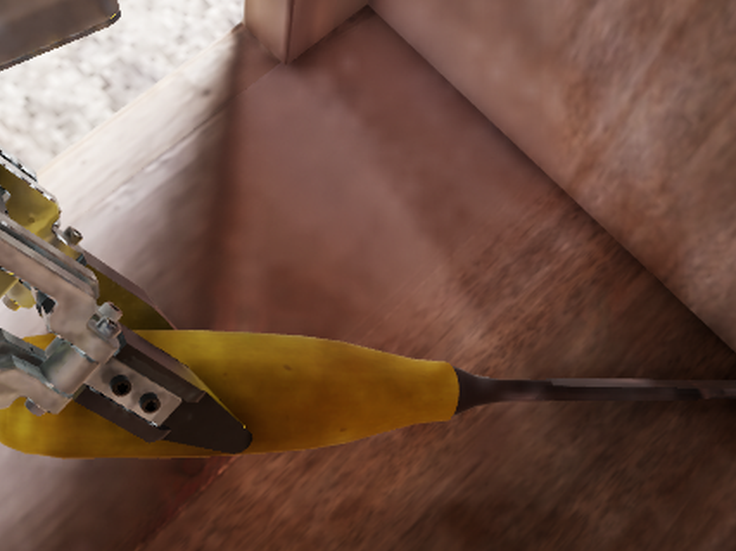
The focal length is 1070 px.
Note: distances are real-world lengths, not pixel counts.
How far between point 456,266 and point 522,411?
63mm

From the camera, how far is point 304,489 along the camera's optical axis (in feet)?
1.26

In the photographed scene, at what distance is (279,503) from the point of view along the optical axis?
38.2 cm

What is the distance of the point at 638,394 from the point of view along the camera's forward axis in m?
0.38

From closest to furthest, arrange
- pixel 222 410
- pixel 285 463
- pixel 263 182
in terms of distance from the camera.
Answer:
pixel 222 410 < pixel 285 463 < pixel 263 182

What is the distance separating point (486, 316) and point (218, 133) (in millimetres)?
129

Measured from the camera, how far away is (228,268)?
16.22 inches

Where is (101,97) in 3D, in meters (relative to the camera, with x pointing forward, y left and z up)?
(0.507, 0.123, 0.082)

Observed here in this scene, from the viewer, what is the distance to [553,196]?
0.44 metres

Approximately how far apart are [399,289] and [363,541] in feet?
0.32

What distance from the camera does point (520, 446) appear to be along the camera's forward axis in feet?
1.32

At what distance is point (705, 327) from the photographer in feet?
1.41

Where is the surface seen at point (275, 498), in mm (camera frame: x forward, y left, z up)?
(383, 33, -80)

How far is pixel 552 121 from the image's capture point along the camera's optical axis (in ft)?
1.38

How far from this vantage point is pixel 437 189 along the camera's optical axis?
1.433ft

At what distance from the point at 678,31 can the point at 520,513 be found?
0.18 metres

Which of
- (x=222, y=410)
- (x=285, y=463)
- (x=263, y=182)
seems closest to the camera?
(x=222, y=410)

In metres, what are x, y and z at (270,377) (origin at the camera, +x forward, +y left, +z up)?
(0.313, 0.028, -0.030)

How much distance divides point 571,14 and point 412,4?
0.09 metres

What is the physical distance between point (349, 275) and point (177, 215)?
7.0cm

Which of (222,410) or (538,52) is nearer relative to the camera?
(222,410)

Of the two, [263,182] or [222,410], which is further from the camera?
[263,182]
